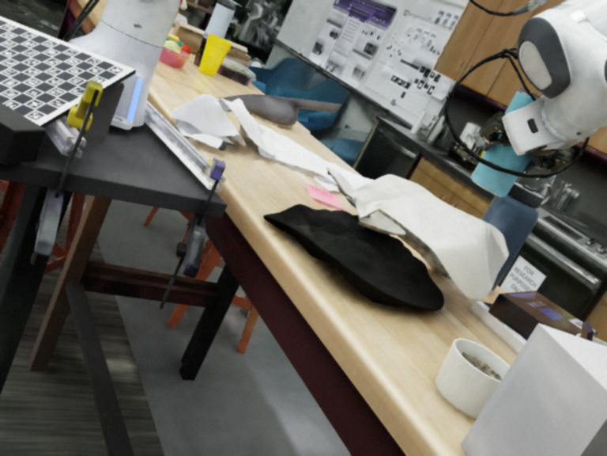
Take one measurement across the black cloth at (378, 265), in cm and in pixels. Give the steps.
Real size ≈ 26.8 cm
Edges: (298, 204), (437, 310)
Size in pixels = √((437 - 298)² + (310 - 204)²) = 175 px
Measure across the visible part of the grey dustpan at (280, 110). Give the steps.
Real size ≈ 8.2 cm
Edges: (278, 125), (282, 97)
Size in pixels = √((282 - 278)² + (125 - 97)²) = 28 px
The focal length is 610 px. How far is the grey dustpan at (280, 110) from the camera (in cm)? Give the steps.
Depth = focal length × real size / size in pixels = 610 × 8.2 / 28 = 178.6 cm
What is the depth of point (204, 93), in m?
1.780
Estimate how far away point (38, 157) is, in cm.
78.6
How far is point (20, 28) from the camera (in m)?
0.940
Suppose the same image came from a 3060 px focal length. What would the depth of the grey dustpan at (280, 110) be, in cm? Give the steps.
Depth = focal length × real size / size in pixels = 3060 × 8.2 / 28 = 896.1 cm
